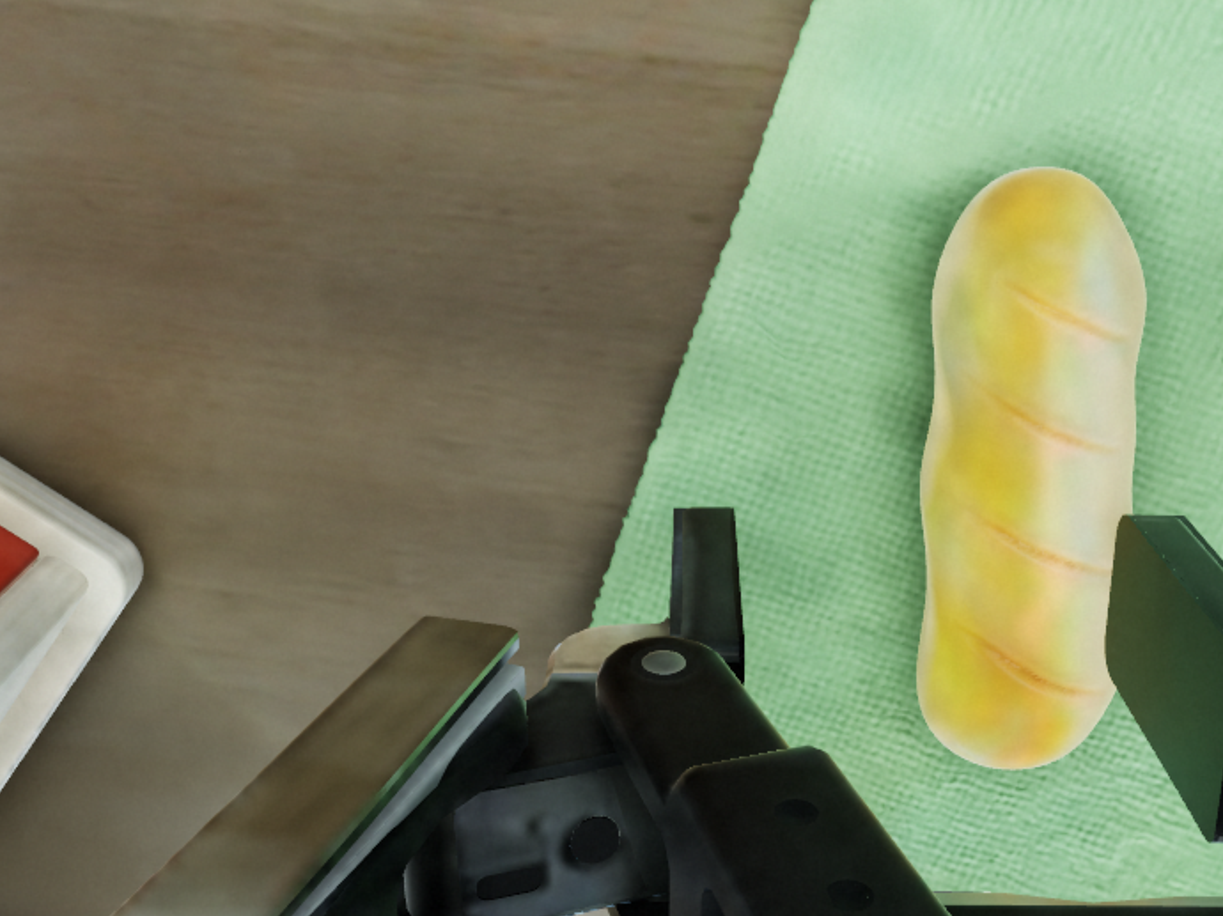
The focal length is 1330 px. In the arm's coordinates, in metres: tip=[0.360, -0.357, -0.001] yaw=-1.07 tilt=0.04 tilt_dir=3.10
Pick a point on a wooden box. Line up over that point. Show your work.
Wooden box: at (45, 656)
Going straight down, the gripper lands at: (869, 411)
Error right in the picture ≈ -0.143 m
Error up in the picture ≈ -0.045 m
Picture right, in the arm's axes = (cos(yaw), sin(yaw)) = (cos(-1.07), sin(-1.07)) = (0.480, -0.877)
Picture up, in the arm's axes = (-sin(yaw), cos(yaw)) = (0.877, 0.480)
Move = error right * picture right + error up * picture up = -0.143 * (0.480, -0.877) + (-0.045) * (0.877, 0.480) = (-0.108, 0.104) m
Target = tip + move = (0.360, -0.357) + (-0.108, 0.104) = (0.252, -0.253) m
Length of the move = sqrt((-0.108)^2 + 0.104^2) = 0.150 m
Lined up already (within 0.02 m)? 0.150 >= 0.02, so no
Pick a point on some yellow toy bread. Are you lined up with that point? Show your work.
Yellow toy bread: at (1009, 558)
Going straight down, the gripper lands at: (869, 411)
Error right in the picture ≈ 0.019 m
Error up in the picture ≈ -0.014 m
Picture right, in the arm's axes = (cos(yaw), sin(yaw)) = (cos(-1.07), sin(-1.07)) = (0.480, -0.877)
Picture up, in the arm's axes = (-sin(yaw), cos(yaw)) = (0.877, 0.480)
Move = error right * picture right + error up * picture up = 0.019 * (0.480, -0.877) + (-0.014) * (0.877, 0.480) = (-0.003, -0.023) m
Target = tip + move = (0.360, -0.357) + (-0.003, -0.023) = (0.357, -0.380) m
Length of the move = sqrt((-0.003)^2 + (-0.023)^2) = 0.023 m
Lined up (within 0.02 m)? 0.023 >= 0.02, so no
